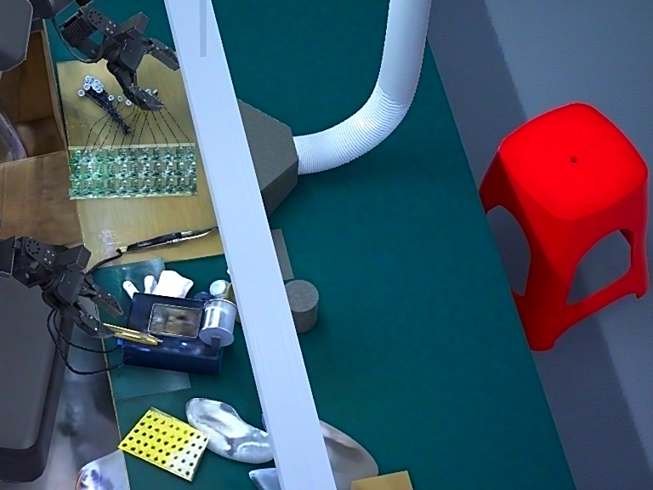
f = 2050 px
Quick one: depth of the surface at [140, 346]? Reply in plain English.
Roughly 13.4 ft.
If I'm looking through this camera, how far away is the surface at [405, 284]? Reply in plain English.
Approximately 14.1 ft.
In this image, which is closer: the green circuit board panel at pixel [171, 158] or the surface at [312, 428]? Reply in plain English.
The closer one is the surface at [312, 428].
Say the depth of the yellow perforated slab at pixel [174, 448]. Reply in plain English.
I'd say 13.2 ft.
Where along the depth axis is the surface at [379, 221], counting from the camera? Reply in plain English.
The depth is 14.4 ft.
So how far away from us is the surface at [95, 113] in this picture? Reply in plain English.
The surface at [95, 113] sits about 14.8 ft away.
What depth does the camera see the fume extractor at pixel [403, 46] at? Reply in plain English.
I'd say 13.5 ft.
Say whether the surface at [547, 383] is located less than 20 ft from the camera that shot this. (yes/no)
yes
